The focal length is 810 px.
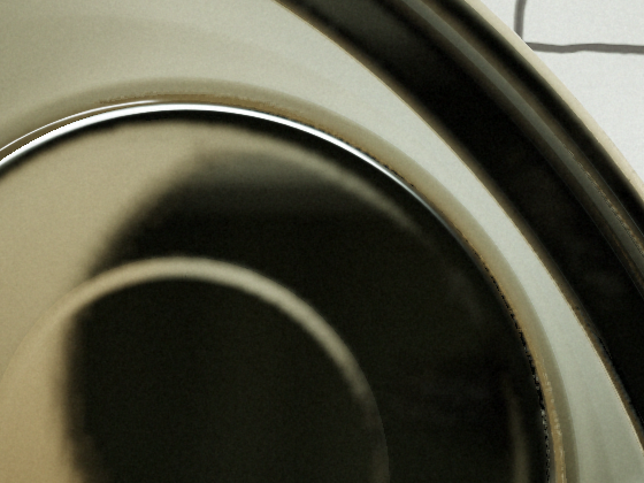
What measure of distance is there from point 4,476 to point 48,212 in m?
0.073

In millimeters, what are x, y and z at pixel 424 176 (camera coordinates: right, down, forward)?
(25, -16, 197)

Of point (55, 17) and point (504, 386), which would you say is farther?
point (504, 386)

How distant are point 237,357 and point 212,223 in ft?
0.116

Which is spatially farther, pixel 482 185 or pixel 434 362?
pixel 434 362

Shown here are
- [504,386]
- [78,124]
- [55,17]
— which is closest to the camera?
[55,17]

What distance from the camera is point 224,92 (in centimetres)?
20.8

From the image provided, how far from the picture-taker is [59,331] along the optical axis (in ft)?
0.725

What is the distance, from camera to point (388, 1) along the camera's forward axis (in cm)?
8.4

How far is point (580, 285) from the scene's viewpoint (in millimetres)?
80

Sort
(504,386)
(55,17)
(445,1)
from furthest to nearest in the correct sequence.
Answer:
(504,386) → (55,17) → (445,1)

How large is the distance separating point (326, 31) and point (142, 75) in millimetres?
126

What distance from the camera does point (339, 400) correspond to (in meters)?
0.206

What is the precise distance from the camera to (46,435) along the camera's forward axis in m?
0.221

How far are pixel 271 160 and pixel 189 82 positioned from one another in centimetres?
2.9

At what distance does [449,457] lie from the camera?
0.658 feet

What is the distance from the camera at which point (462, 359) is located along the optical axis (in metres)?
0.200

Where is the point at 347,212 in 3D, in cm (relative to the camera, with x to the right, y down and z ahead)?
(0.7, -0.7, 20.6)

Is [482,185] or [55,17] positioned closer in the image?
[482,185]

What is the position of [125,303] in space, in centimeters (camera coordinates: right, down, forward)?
(-5.2, 1.6, 21.7)

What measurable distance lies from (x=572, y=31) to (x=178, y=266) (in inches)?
4.71

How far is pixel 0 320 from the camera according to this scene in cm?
22.5

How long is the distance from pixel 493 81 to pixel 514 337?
128mm
